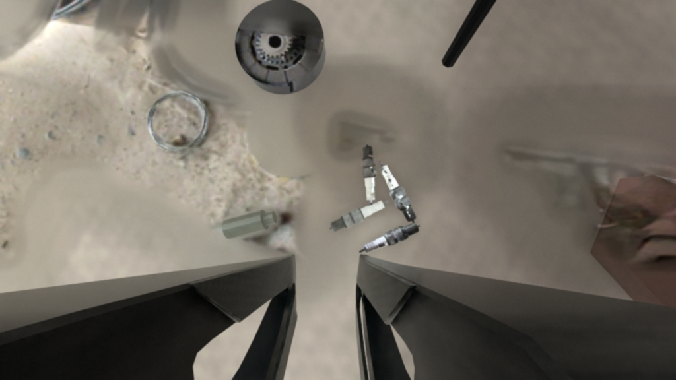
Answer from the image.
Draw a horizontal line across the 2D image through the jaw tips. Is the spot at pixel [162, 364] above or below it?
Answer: below
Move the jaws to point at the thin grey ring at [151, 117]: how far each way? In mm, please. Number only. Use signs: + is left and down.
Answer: 255, -97
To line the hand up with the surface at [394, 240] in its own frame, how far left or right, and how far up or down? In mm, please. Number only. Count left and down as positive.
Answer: -73, 56
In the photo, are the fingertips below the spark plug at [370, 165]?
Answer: yes
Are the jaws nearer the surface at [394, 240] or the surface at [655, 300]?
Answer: surface at [394, 240]
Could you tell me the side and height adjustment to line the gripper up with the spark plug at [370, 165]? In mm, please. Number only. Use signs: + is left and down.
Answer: -44, -32
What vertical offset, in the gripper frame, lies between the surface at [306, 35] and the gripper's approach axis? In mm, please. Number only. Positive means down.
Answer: -196
